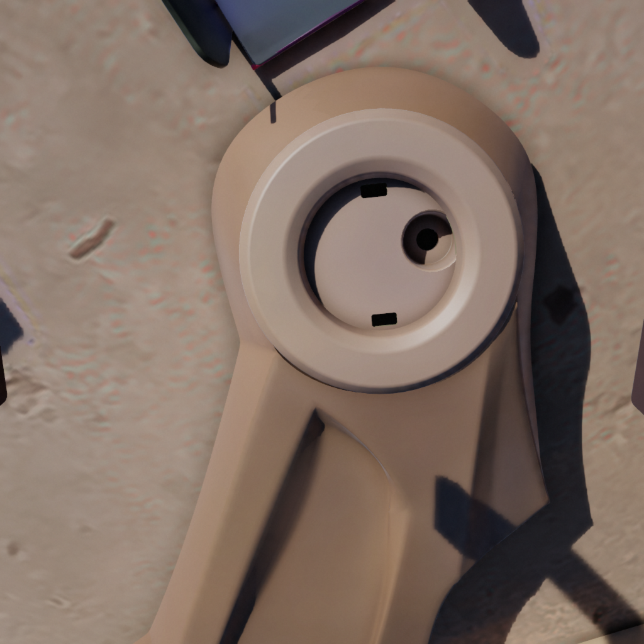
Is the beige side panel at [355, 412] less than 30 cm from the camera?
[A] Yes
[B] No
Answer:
[A]
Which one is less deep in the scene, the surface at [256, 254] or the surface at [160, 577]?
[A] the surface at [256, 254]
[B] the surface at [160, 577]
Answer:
[A]
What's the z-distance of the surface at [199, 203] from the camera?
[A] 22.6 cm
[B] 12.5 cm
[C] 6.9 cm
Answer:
[A]
